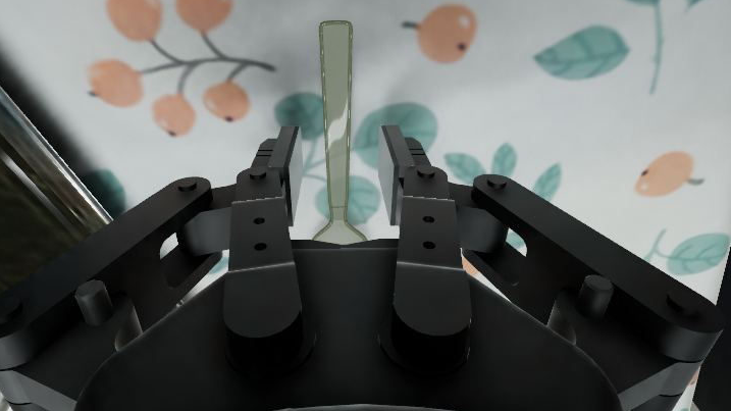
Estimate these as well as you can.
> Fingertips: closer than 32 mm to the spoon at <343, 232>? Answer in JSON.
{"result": false}
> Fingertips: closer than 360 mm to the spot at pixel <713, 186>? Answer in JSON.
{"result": true}
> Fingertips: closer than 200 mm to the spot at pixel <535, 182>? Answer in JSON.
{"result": true}
